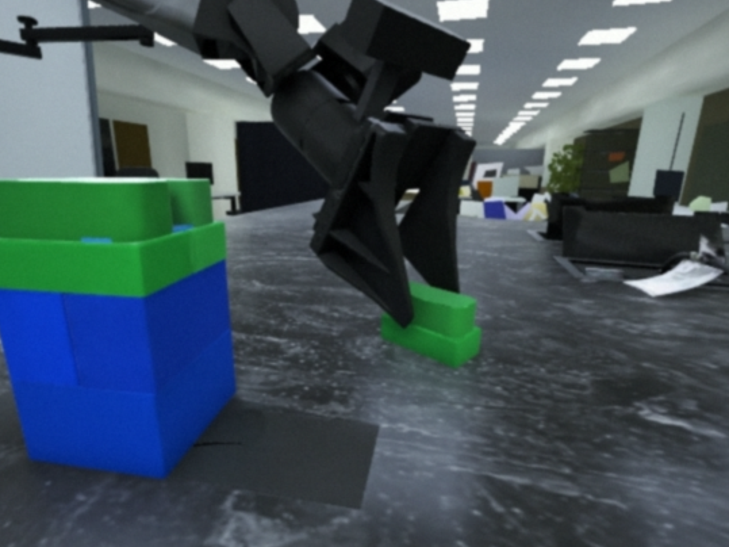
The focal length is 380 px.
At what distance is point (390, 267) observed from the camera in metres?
0.240

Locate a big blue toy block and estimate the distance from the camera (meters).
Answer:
(145, 450), 0.146 meters

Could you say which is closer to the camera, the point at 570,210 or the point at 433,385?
the point at 433,385

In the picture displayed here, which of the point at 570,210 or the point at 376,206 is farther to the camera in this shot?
the point at 570,210

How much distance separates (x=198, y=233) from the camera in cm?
16.0

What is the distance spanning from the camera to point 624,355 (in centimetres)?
26.3

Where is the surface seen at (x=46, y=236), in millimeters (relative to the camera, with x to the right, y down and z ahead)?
(-111, -13, 128)

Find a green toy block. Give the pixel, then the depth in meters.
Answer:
[42, 241], 0.127 meters

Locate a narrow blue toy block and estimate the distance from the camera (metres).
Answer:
(29, 352), 0.140 metres

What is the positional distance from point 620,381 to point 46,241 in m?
0.292

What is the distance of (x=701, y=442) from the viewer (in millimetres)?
180

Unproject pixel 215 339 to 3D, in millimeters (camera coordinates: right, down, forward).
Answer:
(-73, 32, 182)

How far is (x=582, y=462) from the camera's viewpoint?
0.165 metres

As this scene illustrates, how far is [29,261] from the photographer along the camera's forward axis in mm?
129

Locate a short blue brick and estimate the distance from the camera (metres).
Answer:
[135,328], 0.132 metres

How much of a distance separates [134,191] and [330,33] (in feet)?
0.723

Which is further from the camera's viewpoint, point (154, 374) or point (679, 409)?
point (679, 409)

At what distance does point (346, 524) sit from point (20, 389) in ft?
0.451

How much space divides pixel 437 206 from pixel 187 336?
0.193m

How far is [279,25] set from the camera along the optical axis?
25.3cm

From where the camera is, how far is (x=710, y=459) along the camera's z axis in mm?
169
